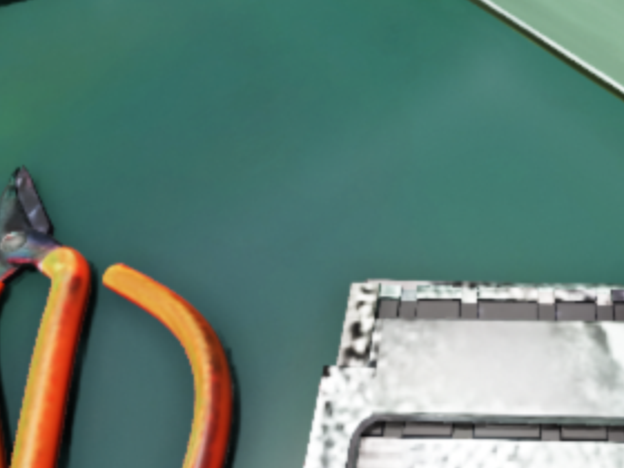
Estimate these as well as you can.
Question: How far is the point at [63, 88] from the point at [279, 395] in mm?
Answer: 138

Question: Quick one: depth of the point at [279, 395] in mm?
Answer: 140

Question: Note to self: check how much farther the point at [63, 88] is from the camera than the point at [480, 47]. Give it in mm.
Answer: 36

